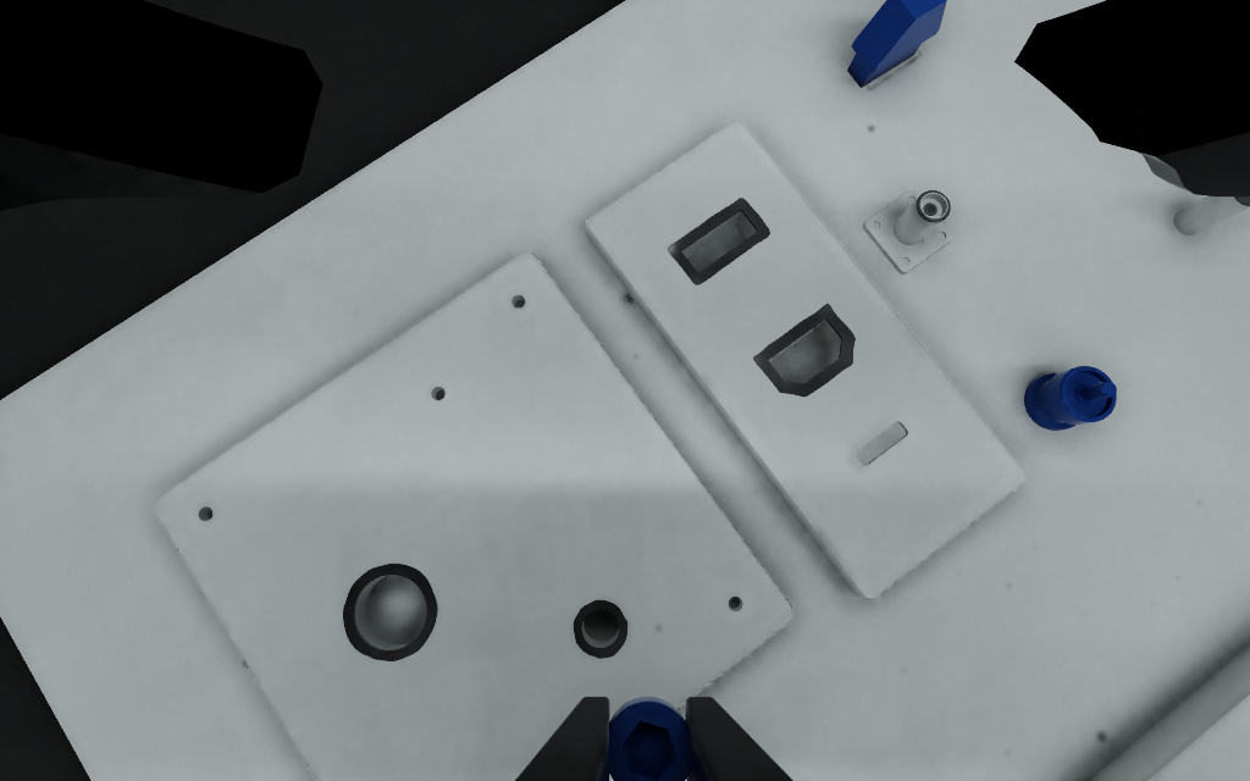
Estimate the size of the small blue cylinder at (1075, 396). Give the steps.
True span ≈ 2.3 cm
Edges: (1025, 409), (1116, 387)
Apparent span = √((1116 - 1025)² + (409 - 387)²) = 94 px
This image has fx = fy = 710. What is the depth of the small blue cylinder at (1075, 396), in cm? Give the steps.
Distance = focal length × true span / apparent span = 710 × 2.3 / 94 = 17.4 cm
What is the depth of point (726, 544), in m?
0.169
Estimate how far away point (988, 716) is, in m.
0.172
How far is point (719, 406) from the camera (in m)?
0.178
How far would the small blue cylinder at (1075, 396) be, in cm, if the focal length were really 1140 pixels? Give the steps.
Distance = focal length × true span / apparent span = 1140 × 2.3 / 94 = 27.9 cm
